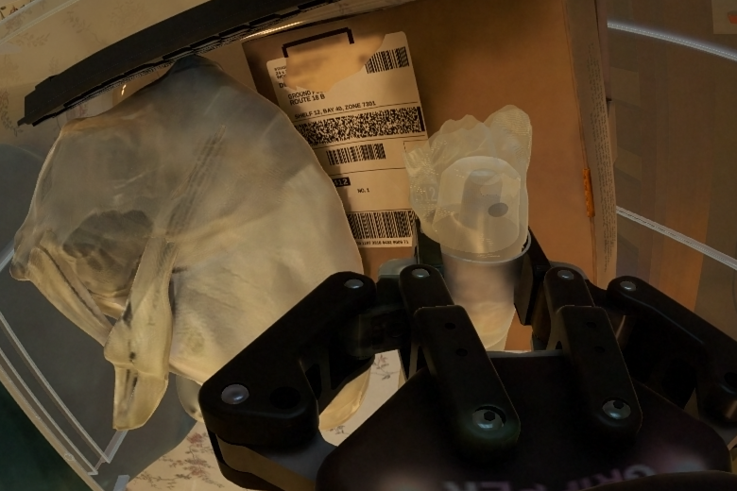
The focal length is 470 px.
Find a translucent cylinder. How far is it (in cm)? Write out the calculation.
Location: (481, 169)
Endpoints: (420, 228), (528, 228)
Span in pixels = 528 - 420 = 108 px
Actual span ≈ 3.5 cm
Distance from the camera = focal length * actual span / span in pixels = 470 * 3.5 / 108 = 15.2 cm
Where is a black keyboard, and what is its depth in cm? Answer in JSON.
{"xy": [168, 44], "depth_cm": 23.8}
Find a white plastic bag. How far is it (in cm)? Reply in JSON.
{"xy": [201, 164], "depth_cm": 24.7}
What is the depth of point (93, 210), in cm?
23.4
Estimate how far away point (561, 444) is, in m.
0.076
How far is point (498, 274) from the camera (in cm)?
14.5
